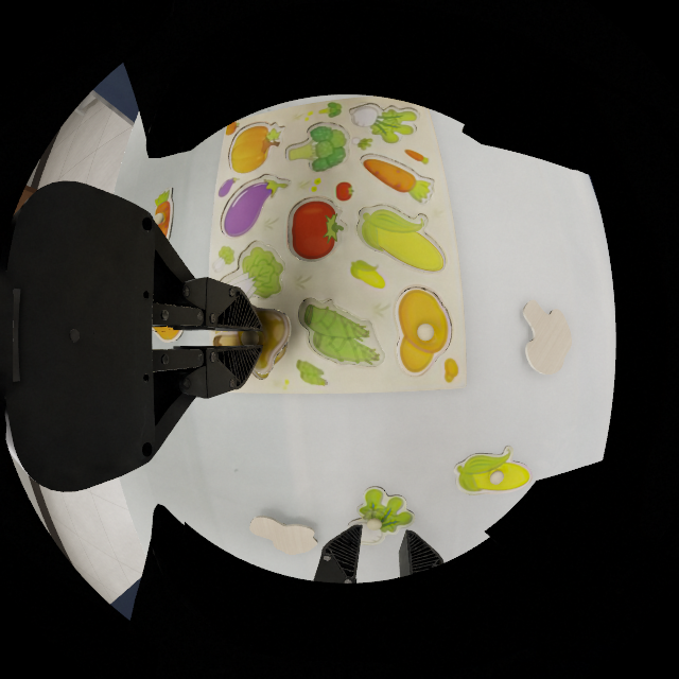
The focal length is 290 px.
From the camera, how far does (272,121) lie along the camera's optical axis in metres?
0.239

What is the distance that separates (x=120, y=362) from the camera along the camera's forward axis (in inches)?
2.41

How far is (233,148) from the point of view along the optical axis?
248mm

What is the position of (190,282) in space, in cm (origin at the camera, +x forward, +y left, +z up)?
(11.3, 6.5, 2.5)

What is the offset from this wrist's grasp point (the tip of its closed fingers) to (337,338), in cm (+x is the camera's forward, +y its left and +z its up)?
(3.5, -6.4, 0.0)

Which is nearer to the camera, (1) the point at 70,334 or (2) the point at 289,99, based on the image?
(2) the point at 289,99

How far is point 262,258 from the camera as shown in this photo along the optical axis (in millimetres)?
242

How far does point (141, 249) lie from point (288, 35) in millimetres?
80

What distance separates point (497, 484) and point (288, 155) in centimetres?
36.1

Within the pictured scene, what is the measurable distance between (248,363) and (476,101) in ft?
0.578

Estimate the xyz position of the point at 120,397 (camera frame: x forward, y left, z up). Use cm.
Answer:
(6.0, 5.8, -1.5)

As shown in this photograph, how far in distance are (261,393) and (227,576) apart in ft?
0.777

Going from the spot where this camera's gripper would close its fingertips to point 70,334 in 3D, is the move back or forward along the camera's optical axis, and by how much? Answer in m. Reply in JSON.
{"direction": "back", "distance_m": 0.152}

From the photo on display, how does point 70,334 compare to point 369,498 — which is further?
point 369,498

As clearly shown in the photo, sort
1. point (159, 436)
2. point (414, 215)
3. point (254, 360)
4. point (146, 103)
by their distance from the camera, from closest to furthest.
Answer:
point (146, 103) < point (159, 436) < point (254, 360) < point (414, 215)

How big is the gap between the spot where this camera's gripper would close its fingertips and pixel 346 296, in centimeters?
8.5

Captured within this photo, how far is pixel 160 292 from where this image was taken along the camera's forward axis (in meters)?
0.105

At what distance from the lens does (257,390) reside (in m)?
0.238

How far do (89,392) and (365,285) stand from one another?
20.1 cm

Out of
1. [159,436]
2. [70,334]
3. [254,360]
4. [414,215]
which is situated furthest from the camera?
[414,215]

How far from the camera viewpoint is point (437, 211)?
21.8cm

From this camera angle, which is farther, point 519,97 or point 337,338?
point 337,338

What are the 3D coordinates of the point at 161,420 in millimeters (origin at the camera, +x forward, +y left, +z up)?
(98, 72, -33)

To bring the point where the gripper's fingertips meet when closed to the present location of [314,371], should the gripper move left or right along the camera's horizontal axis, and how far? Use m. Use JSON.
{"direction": "right", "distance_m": 0.045}

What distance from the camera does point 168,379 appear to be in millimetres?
109

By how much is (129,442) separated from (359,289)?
0.635 feet

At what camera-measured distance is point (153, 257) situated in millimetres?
73
